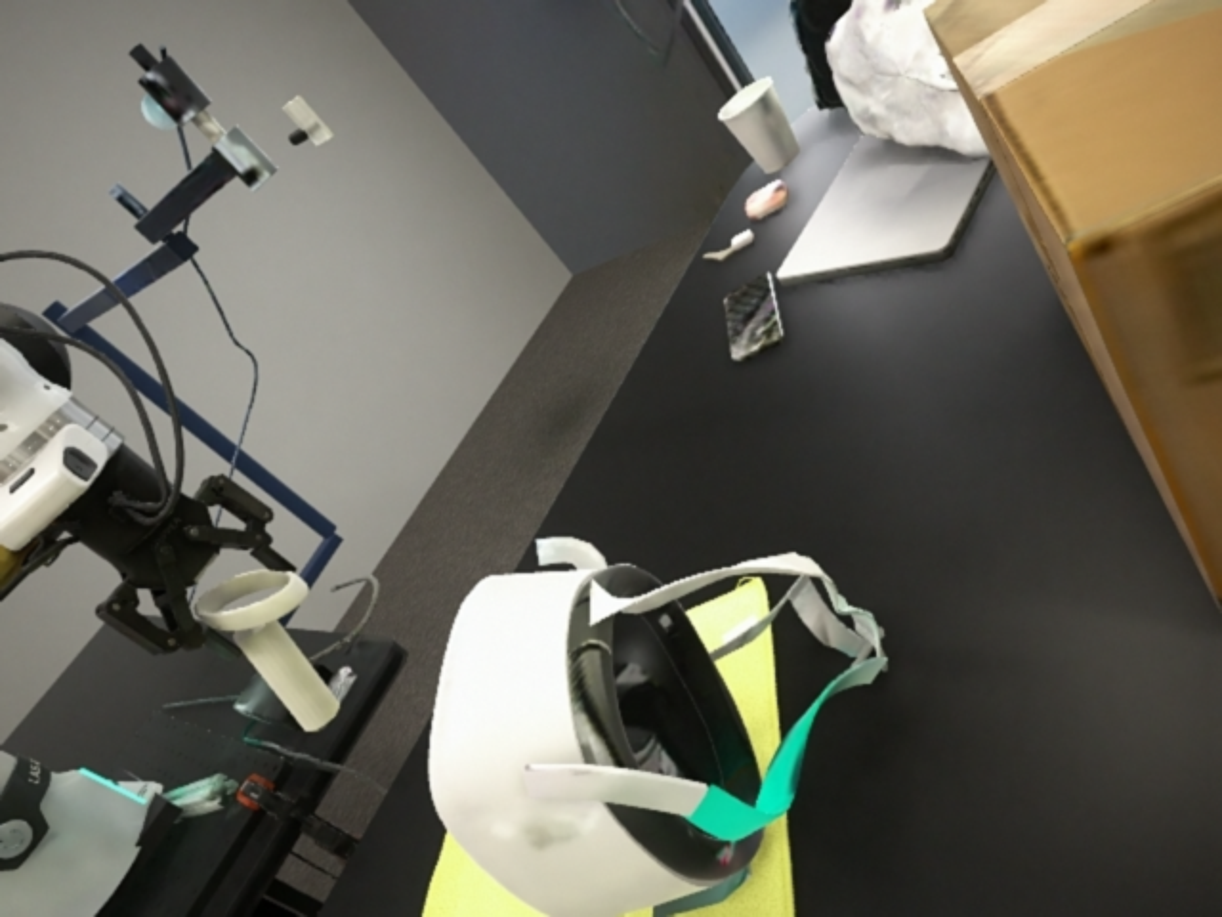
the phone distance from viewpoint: 95.4 centimeters
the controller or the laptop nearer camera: the controller
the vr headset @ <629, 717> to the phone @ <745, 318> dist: 54.5 centimeters
